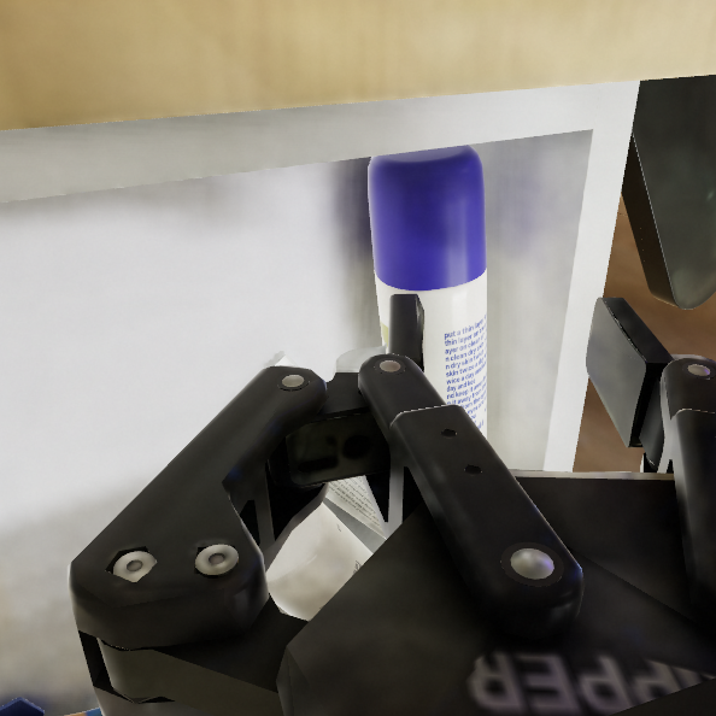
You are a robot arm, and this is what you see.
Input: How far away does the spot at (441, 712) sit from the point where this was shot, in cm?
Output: Measured from the camera, the spot at (441, 712) is 6.5 cm away.
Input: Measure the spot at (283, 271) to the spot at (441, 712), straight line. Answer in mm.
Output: Measured in 3D, the distance from the spot at (283, 271) to the spot at (441, 712) is 159 mm.
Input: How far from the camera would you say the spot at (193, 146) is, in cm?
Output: The spot at (193, 146) has a depth from the camera of 12.4 cm.
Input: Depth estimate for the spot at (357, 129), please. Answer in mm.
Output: The range from the camera to the spot at (357, 129) is 139 mm.
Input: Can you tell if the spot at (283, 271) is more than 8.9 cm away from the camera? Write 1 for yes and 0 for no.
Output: 1
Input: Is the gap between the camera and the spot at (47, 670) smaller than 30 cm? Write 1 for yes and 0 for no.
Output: 1
